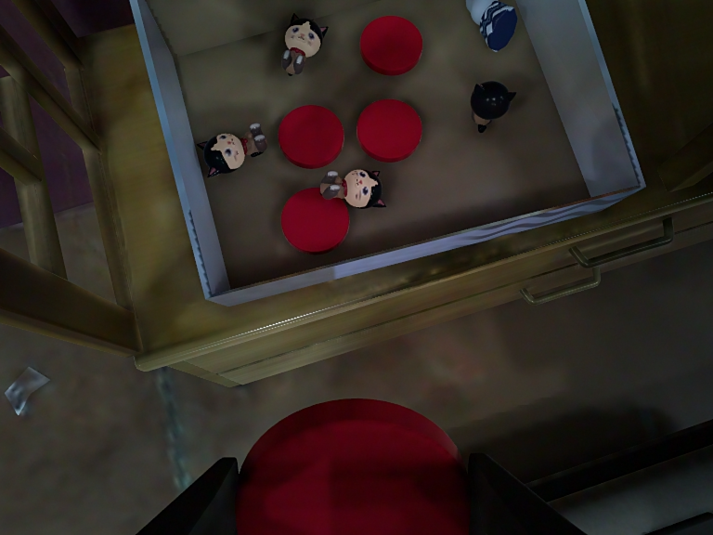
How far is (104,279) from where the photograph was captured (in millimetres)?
754

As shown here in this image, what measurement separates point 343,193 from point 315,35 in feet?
0.388

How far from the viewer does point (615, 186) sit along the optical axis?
36.8 cm

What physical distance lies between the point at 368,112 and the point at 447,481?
33.0cm

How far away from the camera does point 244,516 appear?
10.5 centimetres

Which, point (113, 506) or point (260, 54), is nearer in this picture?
point (260, 54)

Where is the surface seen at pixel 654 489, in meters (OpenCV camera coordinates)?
(0.273, 0.204, 0.532)

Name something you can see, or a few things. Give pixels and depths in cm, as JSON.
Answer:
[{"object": "cat figurine", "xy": [490, 92], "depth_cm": 36.9}]

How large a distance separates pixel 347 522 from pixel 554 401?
2.233 ft

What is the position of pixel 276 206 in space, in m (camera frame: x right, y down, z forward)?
(-0.054, -0.041, 0.391)

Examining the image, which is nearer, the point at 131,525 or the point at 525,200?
the point at 525,200

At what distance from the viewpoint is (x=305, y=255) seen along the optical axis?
383 millimetres

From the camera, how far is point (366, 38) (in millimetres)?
415

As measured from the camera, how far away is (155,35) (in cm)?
36.1

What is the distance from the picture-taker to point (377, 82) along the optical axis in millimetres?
415

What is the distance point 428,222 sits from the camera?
0.390m

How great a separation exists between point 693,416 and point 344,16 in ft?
2.113
